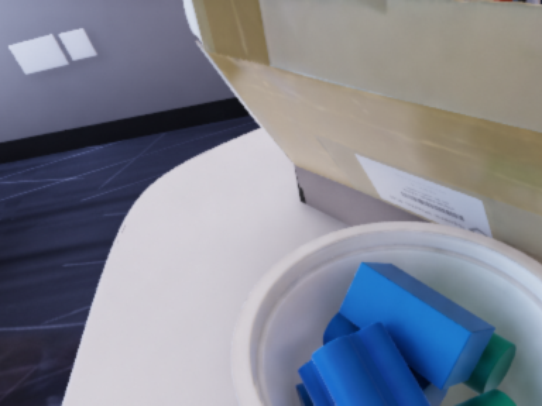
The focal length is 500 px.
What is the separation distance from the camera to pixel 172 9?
197.4cm

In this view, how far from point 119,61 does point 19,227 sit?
2.519 feet

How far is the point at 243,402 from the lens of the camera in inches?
7.94

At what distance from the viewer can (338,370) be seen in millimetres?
202

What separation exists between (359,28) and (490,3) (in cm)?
5.6

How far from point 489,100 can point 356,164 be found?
0.411 ft

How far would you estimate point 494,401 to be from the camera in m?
0.21

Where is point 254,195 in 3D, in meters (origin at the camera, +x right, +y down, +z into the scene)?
(-0.014, -0.007, 0.426)

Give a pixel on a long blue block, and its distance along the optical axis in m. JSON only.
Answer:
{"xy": [438, 355], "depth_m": 0.211}

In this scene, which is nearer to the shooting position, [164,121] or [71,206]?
[71,206]

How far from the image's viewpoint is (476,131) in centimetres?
18.5

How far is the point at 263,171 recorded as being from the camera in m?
0.45

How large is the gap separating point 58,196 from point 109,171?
21.8 cm

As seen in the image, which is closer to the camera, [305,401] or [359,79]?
[359,79]

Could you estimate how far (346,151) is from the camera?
28.4 centimetres

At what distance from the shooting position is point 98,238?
5.543 feet

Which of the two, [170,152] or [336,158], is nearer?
[336,158]

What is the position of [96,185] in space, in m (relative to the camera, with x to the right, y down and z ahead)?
(-0.683, -0.069, 1.977)
